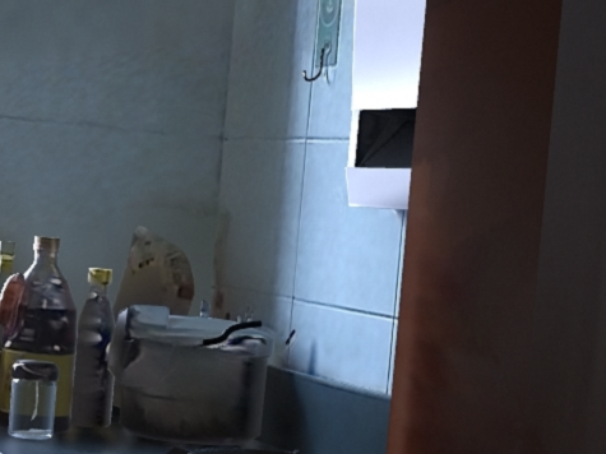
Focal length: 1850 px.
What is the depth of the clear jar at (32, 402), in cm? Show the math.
Real size ≈ 11.5 cm
Edges: (29, 438), (36, 360)
Size in the image = √((36 − 29)² + (438 − 360)²) = 78 px
Distance = focal length × real size ÷ size in the image = 1850 × 11.5 ÷ 78 = 272.8 cm
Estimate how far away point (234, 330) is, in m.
2.818
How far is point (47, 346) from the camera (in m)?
2.811
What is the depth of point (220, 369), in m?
2.828
